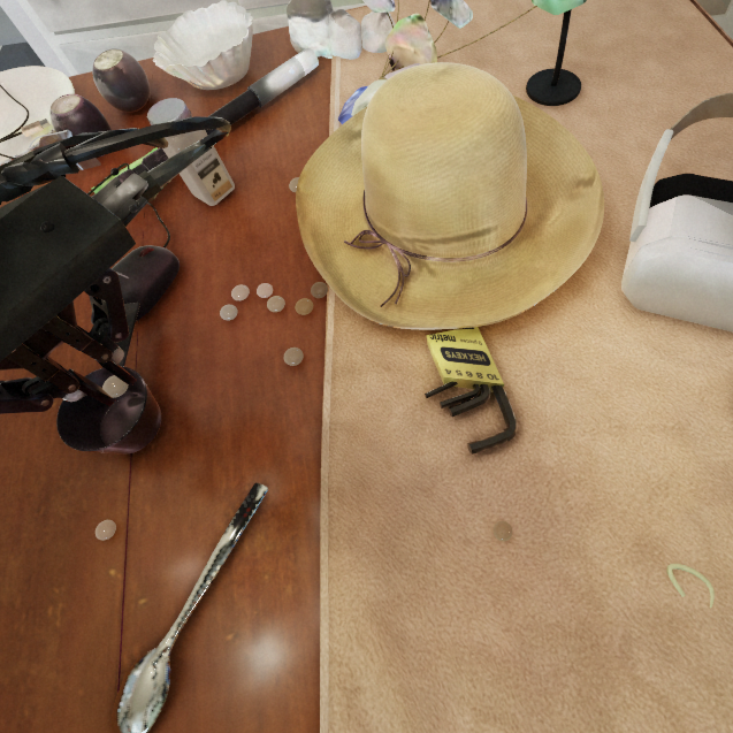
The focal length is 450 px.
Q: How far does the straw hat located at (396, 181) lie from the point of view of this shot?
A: About 402 millimeters from the camera.
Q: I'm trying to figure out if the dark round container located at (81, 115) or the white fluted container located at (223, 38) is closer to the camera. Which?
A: Closer: the dark round container
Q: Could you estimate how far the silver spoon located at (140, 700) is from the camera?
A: Close to 328 millimeters.
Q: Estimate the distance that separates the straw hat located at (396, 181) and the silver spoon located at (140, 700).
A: I'd say 461 millimeters.
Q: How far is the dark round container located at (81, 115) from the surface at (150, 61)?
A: I'd say 212 millimeters.
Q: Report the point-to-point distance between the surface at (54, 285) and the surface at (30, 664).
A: They're about 349 millimeters apart.
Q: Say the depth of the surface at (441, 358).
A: Somewhere near 413 millimeters.
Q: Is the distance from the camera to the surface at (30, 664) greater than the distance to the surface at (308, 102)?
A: no
